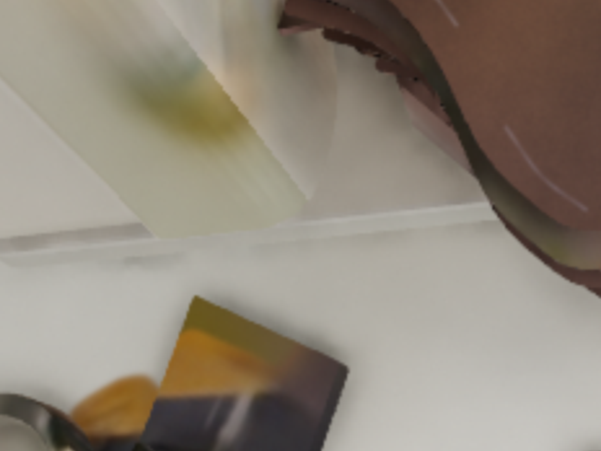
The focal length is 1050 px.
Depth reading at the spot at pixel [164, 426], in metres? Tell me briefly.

Roughly 0.431 meters from the viewpoint.

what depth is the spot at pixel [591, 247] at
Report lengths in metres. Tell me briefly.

Looks like 0.313 meters.

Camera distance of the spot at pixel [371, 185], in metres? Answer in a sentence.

It's about 0.423 meters away.

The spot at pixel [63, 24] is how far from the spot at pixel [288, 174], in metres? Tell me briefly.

Close to 0.115 meters.

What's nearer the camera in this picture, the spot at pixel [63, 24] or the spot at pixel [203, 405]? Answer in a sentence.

The spot at pixel [63, 24] is in front.

